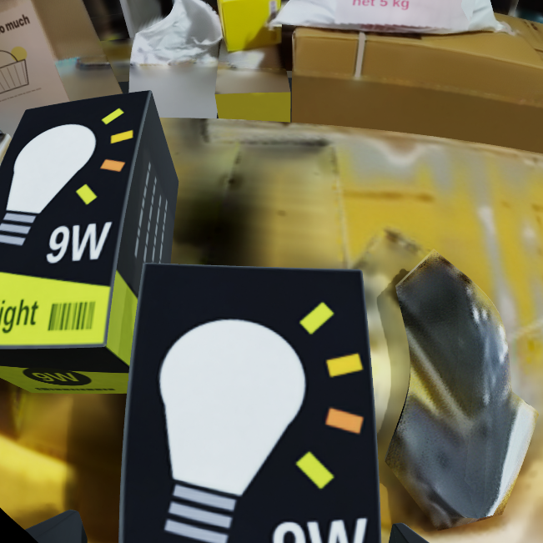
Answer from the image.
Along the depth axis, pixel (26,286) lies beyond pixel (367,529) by 31 mm.
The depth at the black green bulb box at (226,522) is 83 mm.
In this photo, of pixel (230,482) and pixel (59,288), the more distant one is pixel (59,288).
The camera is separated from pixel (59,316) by 107 mm.
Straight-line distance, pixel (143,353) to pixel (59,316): 28 mm.
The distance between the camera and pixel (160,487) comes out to 87 mm.
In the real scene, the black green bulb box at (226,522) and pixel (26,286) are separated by 85 mm, point to point.
